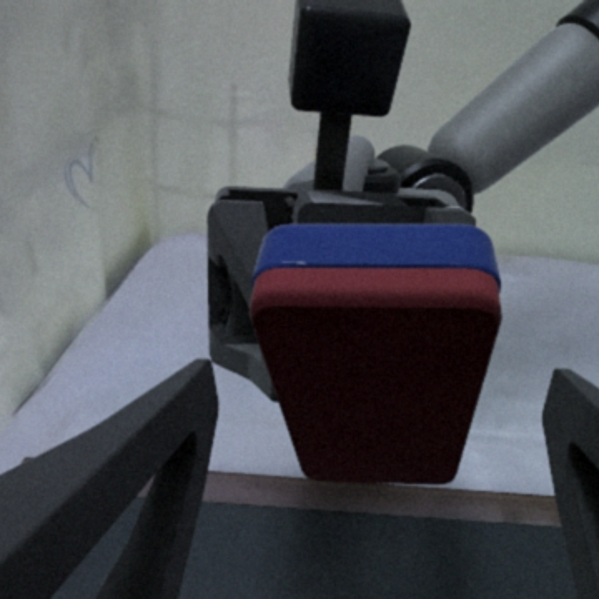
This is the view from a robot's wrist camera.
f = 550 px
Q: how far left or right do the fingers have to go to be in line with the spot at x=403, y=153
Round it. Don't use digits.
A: Right: two centimetres
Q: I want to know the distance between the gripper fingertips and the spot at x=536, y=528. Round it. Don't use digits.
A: Thirty-two centimetres
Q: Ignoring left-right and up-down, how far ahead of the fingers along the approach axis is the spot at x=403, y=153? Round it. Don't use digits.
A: Twenty-eight centimetres
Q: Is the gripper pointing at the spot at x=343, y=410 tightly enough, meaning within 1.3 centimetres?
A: Nope
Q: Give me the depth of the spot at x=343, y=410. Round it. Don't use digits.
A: Fifteen centimetres
